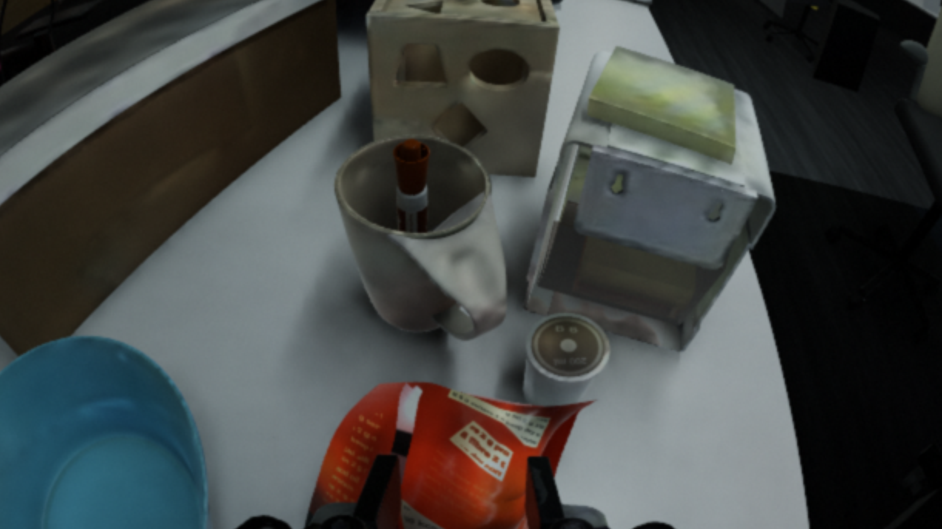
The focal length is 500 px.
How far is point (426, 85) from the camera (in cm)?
37.3
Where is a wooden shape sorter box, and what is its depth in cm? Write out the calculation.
Location: (440, 96)
Edges: (368, 59), (551, 77)
Span in the image = √((551 - 368)² + (77 - 59)²) = 184 px
Real span ≈ 13.9 cm
Distance = focal length · real span / span in the image = 500 · 13.9 / 184 = 37.8 cm
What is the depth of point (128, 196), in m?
0.30
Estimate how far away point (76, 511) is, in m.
0.19
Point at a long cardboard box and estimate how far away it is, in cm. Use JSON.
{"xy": [74, 124], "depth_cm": 23.6}
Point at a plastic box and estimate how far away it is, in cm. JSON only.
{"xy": [697, 236], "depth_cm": 24.1}
